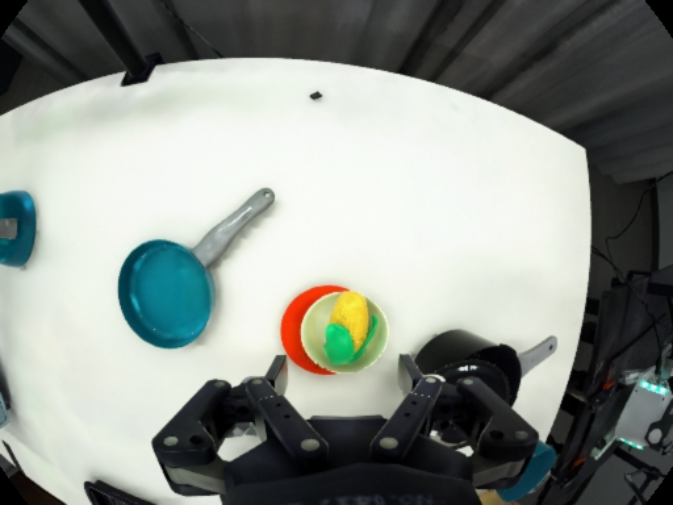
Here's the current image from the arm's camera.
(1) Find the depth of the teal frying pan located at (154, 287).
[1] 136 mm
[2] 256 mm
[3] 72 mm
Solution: [2]
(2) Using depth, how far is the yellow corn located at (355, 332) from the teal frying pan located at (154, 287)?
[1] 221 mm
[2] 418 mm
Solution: [1]
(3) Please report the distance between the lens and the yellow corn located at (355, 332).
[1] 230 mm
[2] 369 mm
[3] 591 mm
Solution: [1]
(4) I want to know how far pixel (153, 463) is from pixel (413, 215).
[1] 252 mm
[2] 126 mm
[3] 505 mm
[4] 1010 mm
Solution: [3]
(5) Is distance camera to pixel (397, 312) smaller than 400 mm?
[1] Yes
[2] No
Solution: [1]
